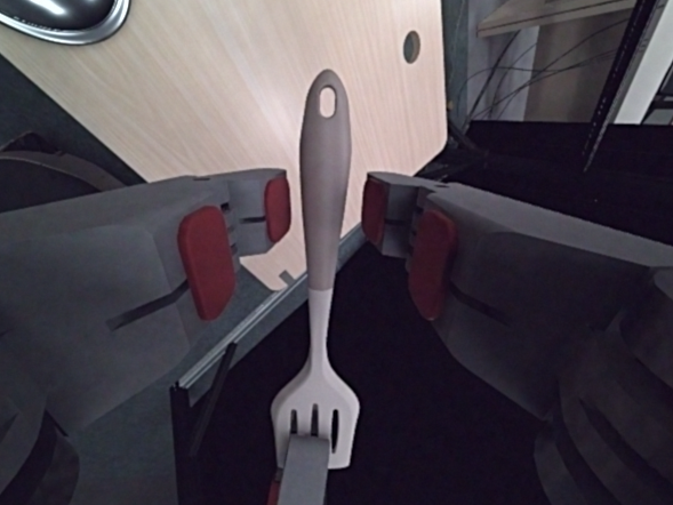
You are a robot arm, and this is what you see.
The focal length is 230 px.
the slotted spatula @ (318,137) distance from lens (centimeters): 11.1
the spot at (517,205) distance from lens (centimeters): 6.4
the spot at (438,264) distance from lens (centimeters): 6.1
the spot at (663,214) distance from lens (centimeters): 98.2
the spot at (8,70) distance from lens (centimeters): 60.2
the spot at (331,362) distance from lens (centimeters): 122.9
